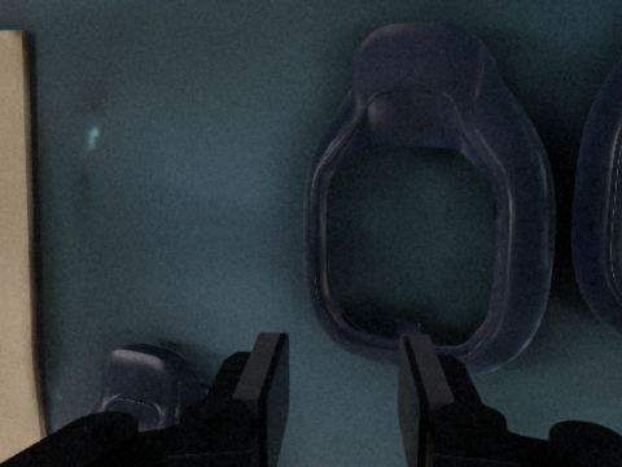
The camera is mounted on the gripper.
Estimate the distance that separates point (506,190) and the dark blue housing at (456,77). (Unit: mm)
About 39 millimeters
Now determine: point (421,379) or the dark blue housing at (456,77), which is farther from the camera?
The dark blue housing at (456,77)
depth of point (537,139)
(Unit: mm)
About 208 millimeters
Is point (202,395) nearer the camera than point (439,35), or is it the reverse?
Point (439,35)
